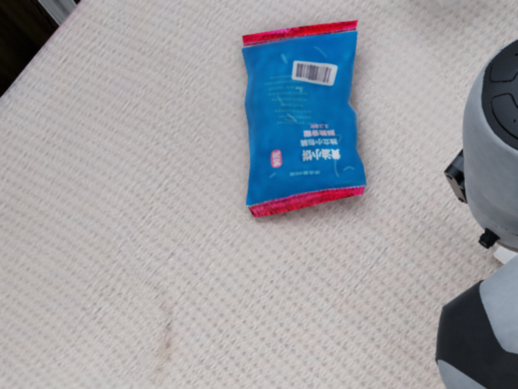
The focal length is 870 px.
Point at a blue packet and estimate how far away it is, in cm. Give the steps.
Position in the image: (282, 86)
Edge pixels: (297, 26), (307, 206)
Apparent size = sqrt((307 - 297)^2 + (206 - 26)^2) = 180 px
Physical size ≈ 18.6 cm
Distance from the camera = focal length * physical size / apparent size = 870 * 18.6 / 180 = 89.9 cm
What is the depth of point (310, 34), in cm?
86.3
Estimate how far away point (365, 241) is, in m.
0.827
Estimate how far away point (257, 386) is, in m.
0.817
